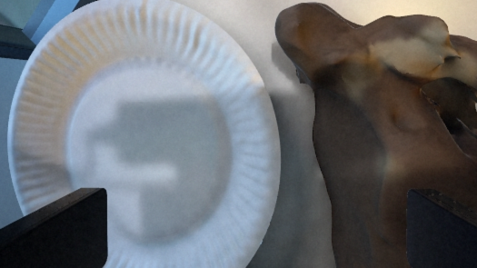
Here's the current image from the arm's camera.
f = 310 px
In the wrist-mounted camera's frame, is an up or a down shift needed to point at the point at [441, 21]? up
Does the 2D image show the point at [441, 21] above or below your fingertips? above
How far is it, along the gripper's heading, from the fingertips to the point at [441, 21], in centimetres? 4.0 cm
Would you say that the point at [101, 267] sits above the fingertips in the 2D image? no
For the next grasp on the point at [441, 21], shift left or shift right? right
